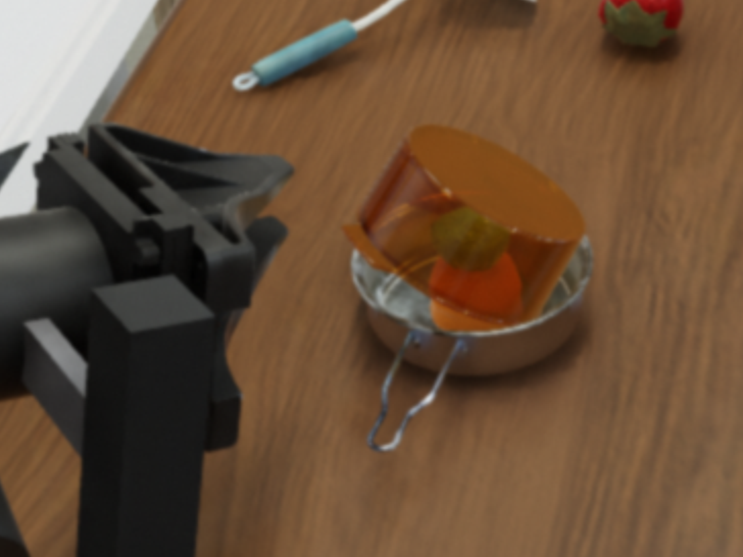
I'm curious how wide the orange transparent bowl at pixel (521, 221) is. Give it in inches. 3 inches
Checking: how far is the silver pan at pixel (390, 319) from my camera right now in inches? 28 inches
Which one is less deep in the scene, the red toy strawberry at pixel (629, 1) or the orange transparent bowl at pixel (521, 221)? the orange transparent bowl
